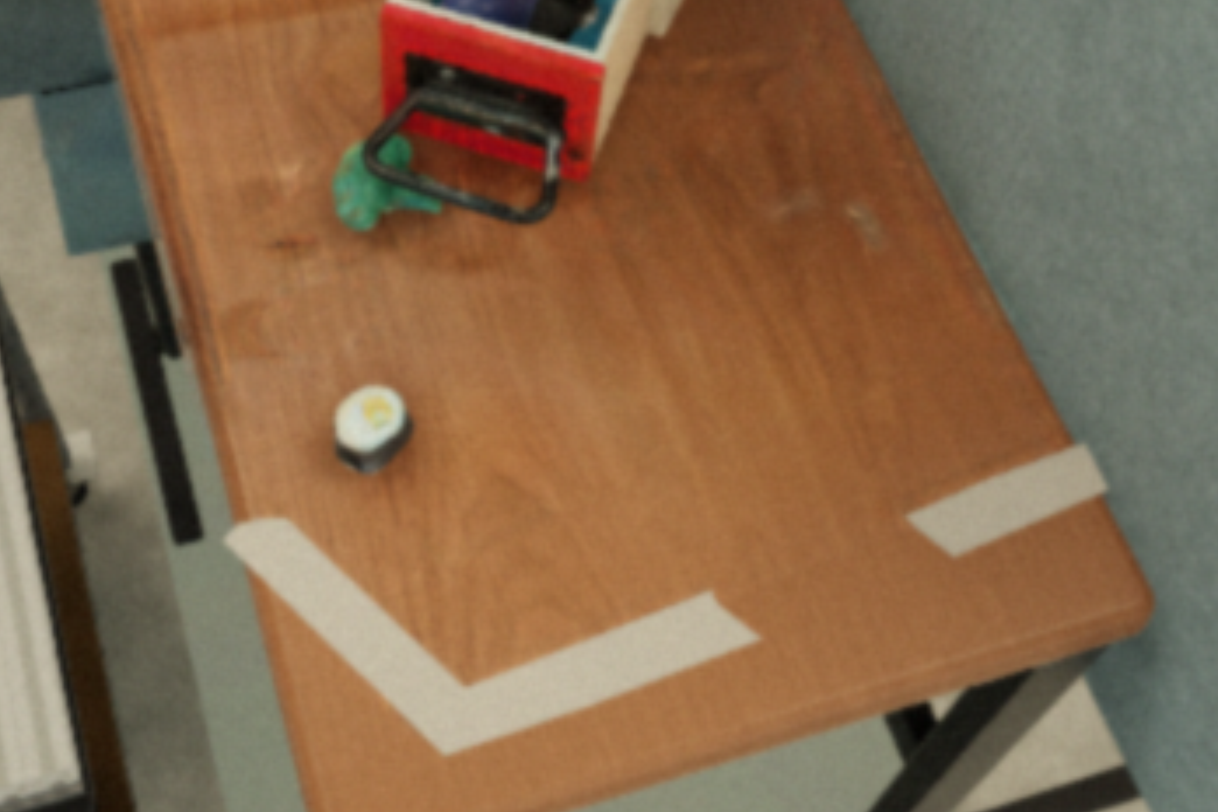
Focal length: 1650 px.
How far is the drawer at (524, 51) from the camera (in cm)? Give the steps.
True span ~ 13.0 cm
Endpoints: (385, 5), (622, 84)
Span in the image = sqrt((622 - 385)**2 + (84 - 5)**2) = 250 px
Distance = focal length * true span / span in the image = 1650 * 13.0 / 250 = 85.8 cm
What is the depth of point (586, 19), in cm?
79.3
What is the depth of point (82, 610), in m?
1.248
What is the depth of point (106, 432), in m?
1.509
